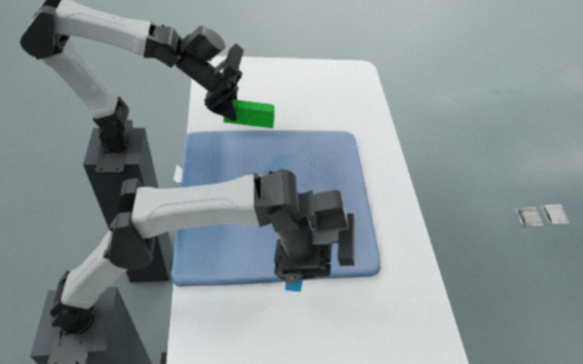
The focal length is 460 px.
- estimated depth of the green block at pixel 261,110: 1.20m.
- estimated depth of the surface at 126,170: 1.31m.
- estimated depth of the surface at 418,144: 2.39m.
